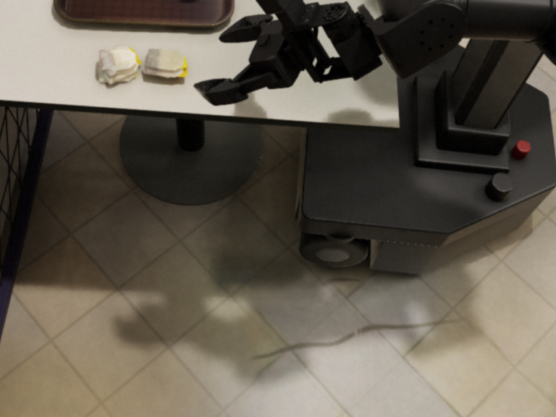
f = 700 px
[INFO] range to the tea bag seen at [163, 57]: 1.14 meters
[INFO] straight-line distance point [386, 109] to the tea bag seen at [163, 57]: 0.38 meters
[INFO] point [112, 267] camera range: 1.77 meters
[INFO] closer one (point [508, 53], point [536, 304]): Point [508, 53]
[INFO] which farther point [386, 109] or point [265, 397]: Point [265, 397]
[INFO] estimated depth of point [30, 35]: 1.17 meters
